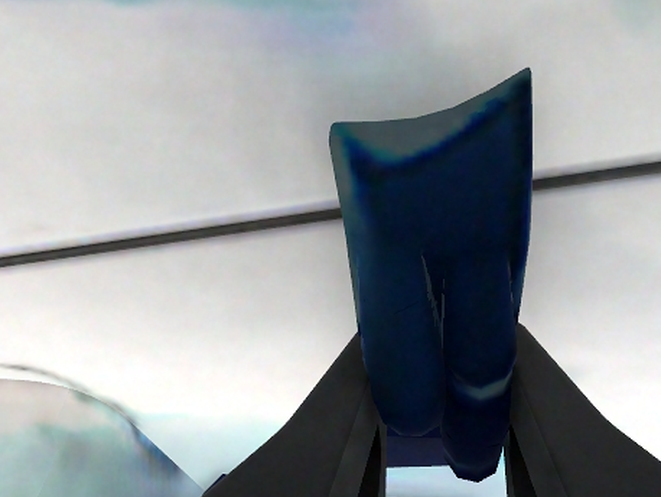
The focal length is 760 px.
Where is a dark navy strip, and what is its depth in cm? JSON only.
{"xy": [443, 372], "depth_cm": 9.6}
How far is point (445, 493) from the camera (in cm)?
20.3
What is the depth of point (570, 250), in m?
0.128
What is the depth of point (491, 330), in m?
0.089
